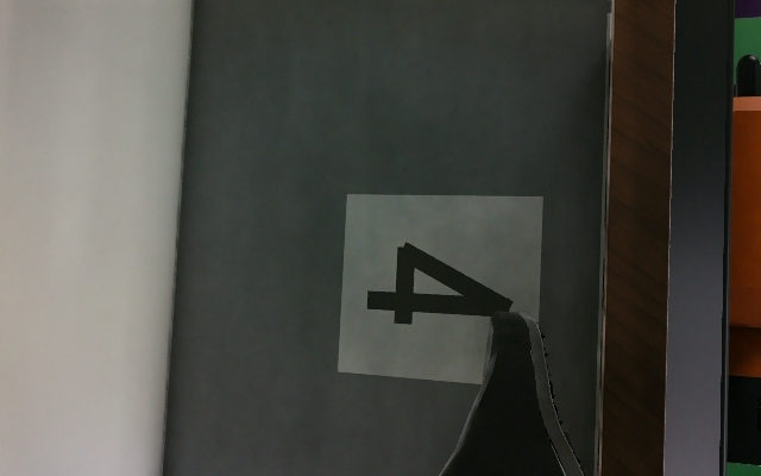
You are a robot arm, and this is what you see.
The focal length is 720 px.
Input: Would the hand remain short of pixel <706, 238> following a 6 inches forward move along its axis? Return a boolean.
Output: False
Input: left or right for pixel <706, 238>
Output: right
Input: My fingers vs pixel <106, 462>: how far apart, left to right? Report lengths in inches. Round it. Count right as positive.
Output: -4
Input: From the tips of the fingers, how far forward along the approach axis is pixel <106, 462>? Report lengths in inches. Round it.
Output: 1
Input: Does the direction the gripper faces take it within 0.9 inches of pixel <452, 414>? Return a boolean.
Output: False
Input: To get pixel <106, 462> straight ahead of the gripper, up or down in its camera view?
Output: down
